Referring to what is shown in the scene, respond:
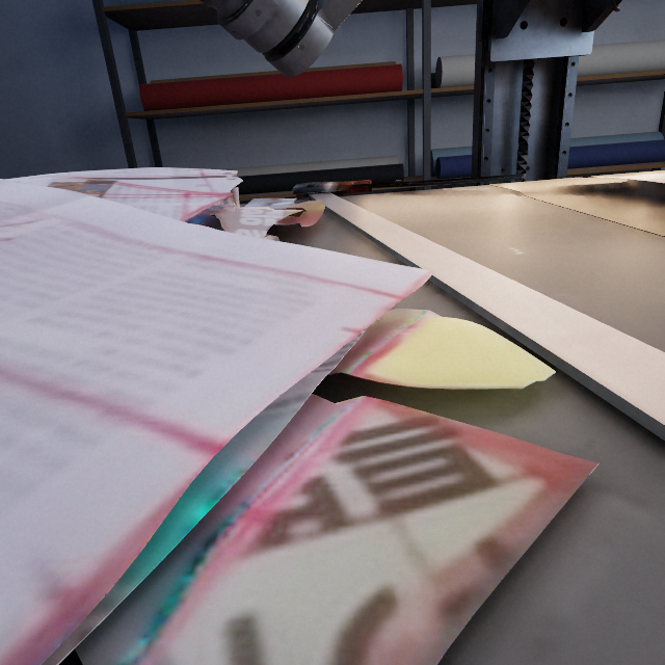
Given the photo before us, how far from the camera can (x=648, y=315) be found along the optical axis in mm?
153

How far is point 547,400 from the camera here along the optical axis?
11.1 cm

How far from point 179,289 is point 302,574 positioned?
92mm

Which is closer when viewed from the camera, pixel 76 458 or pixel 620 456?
pixel 76 458

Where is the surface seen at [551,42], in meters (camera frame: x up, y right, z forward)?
(0.396, 0.298, 0.670)

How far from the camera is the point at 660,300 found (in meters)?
0.16

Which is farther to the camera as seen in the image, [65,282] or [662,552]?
[65,282]

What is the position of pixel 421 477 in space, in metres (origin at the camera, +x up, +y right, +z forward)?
(-0.024, 0.015, 0.083)

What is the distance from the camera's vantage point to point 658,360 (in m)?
0.12

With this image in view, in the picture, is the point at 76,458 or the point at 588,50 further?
the point at 588,50

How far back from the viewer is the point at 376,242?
271 millimetres

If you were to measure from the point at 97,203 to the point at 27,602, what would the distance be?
7.33 inches

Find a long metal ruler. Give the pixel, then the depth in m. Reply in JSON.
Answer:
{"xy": [602, 363], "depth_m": 0.116}

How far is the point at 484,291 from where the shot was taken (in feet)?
0.56

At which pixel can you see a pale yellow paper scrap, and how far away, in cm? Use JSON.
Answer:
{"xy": [398, 335], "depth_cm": 13.6}

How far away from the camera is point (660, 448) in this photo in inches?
3.65

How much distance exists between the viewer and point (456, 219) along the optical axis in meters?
0.33

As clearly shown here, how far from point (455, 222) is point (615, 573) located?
0.904 feet

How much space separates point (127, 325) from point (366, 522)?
0.07 metres
